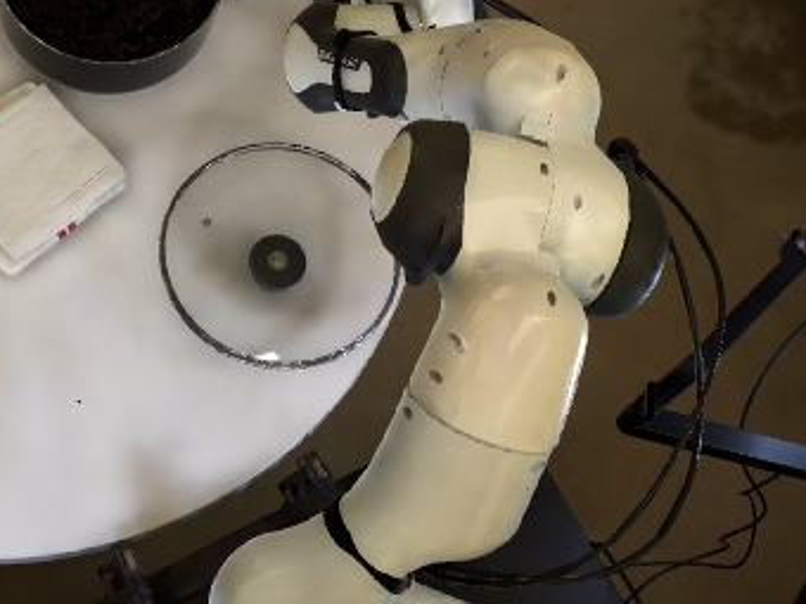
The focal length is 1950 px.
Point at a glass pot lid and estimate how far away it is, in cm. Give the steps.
Location: (273, 278)
Edge pixels: (234, 149), (316, 366)
Span in pixels = √((316 - 234)² + (366 - 149)²) = 232 px
Actual span ≈ 24.7 cm
Distance = focal length · actual span / span in pixels = 1950 · 24.7 / 232 = 207.6 cm
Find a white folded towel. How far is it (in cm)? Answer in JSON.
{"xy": [13, 190], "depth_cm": 200.3}
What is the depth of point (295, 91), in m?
1.75
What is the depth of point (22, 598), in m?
2.58
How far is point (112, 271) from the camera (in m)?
2.01
